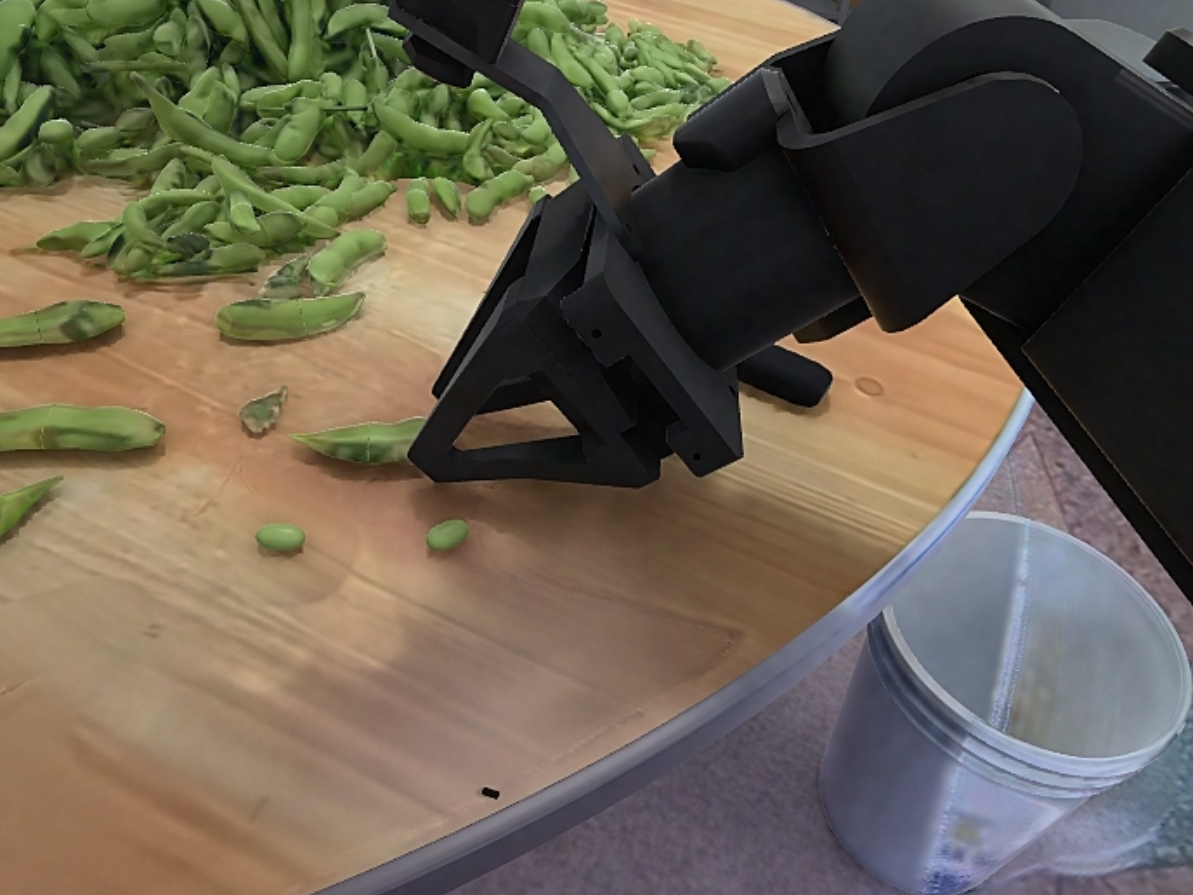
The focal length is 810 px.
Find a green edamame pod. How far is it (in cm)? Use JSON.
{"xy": [118, 437], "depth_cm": 25.8}
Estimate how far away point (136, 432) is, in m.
0.261
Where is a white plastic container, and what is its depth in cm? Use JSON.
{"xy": [933, 793], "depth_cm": 81.2}
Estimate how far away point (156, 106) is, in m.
0.362
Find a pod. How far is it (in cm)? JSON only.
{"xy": [479, 210], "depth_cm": 40.1}
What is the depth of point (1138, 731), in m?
0.806
